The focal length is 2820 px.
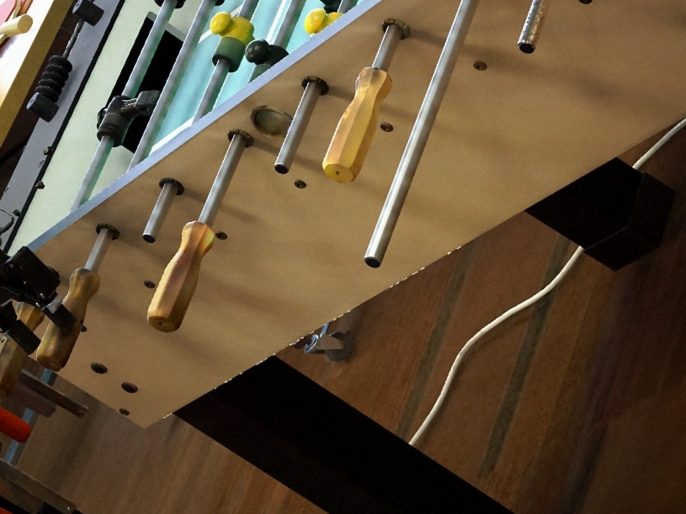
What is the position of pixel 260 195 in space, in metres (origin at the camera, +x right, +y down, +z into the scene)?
(-0.090, -0.067, 3.096)

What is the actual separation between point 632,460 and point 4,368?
899 mm

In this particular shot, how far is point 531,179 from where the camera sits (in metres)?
2.919

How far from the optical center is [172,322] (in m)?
2.874

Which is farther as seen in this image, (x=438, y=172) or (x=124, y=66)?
(x=124, y=66)

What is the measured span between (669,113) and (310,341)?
2.034 m

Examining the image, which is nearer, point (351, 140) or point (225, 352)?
point (351, 140)

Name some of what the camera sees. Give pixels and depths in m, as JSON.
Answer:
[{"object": "foosball rod", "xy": [82, 283], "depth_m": 3.191}]

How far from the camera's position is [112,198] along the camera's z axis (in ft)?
10.474

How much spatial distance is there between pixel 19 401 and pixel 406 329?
1.030 m

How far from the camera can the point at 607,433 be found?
12.507 ft

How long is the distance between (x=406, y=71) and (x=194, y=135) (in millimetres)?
310

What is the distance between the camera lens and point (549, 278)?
4.266m

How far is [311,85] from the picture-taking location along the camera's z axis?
9.486 ft

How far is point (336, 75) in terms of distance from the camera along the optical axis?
2878 mm

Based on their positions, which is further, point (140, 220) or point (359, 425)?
point (359, 425)

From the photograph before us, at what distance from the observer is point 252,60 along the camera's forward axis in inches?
120.19

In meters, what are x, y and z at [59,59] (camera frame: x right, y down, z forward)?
(-0.365, -0.254, 3.630)
